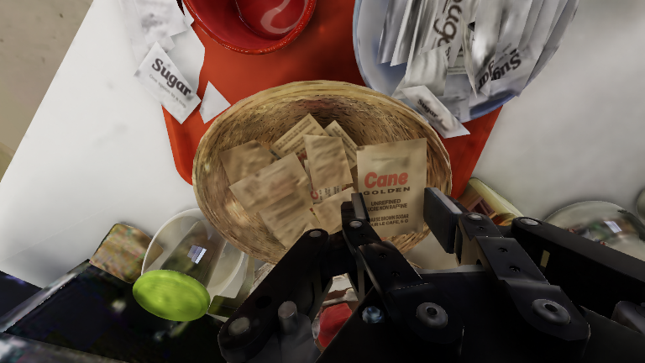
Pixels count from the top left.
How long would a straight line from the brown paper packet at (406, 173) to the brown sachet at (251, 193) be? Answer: About 166 mm
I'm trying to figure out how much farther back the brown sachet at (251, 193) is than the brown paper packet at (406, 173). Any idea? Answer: About 112 mm
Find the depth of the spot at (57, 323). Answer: About 332 mm
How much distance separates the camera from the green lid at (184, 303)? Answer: About 285 mm
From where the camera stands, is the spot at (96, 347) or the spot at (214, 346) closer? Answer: The spot at (96, 347)
